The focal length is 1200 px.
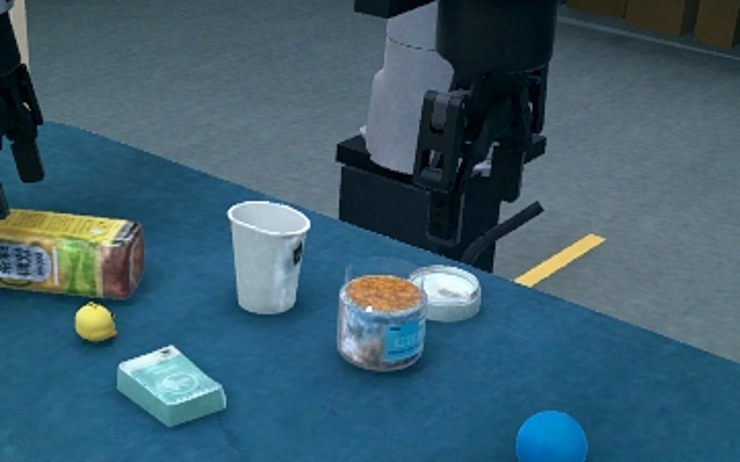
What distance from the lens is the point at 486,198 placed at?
1.412 meters

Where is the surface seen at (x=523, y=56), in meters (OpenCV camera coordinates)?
(0.093, -0.106, 0.728)

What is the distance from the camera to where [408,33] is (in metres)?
1.300

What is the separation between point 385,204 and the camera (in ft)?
4.503

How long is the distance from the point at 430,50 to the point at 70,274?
474 mm

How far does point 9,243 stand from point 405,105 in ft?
1.573

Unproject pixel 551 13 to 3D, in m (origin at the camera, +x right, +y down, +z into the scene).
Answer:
(0.111, -0.132, 0.730)

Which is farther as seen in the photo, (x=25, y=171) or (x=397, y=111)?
(x=397, y=111)

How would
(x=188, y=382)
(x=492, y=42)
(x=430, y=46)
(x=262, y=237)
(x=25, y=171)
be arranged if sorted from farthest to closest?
1. (x=430, y=46)
2. (x=25, y=171)
3. (x=262, y=237)
4. (x=188, y=382)
5. (x=492, y=42)

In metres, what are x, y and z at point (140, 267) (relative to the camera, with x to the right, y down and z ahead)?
(-0.208, 0.034, 1.087)

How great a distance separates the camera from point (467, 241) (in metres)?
1.405

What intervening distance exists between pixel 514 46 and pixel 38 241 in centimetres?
50.5

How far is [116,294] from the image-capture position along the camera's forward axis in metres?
1.051

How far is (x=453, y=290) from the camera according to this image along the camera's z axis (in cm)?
108.6

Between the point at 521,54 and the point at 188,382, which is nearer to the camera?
the point at 521,54

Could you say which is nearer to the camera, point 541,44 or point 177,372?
point 541,44

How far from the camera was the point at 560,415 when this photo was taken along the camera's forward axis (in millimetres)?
844

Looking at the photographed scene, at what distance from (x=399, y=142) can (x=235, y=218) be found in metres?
0.331

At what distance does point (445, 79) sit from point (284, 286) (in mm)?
375

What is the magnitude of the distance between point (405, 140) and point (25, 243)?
0.465 meters

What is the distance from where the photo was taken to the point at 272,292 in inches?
41.13

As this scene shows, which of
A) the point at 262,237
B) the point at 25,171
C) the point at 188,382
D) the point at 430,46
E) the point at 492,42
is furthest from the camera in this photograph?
the point at 430,46

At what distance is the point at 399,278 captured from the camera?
100.9cm
